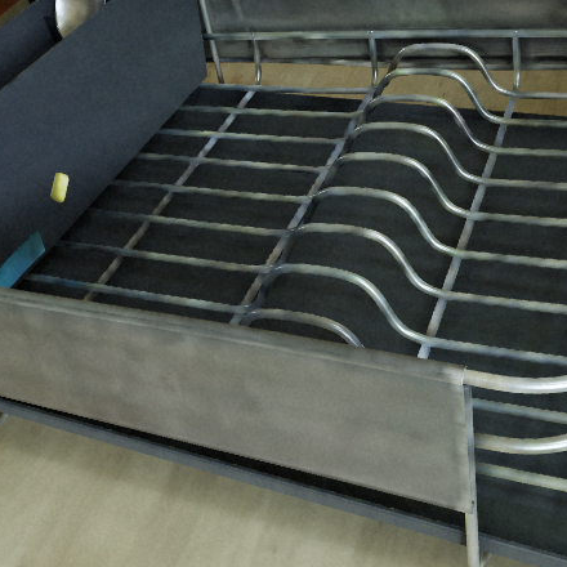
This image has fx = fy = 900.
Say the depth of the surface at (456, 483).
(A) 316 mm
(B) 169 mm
A
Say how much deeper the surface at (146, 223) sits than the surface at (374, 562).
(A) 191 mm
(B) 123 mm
B
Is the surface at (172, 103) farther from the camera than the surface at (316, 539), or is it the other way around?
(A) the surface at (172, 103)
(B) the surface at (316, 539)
A
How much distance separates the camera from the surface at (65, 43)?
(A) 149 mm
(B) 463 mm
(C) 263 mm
B
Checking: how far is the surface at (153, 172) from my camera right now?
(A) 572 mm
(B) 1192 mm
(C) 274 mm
A
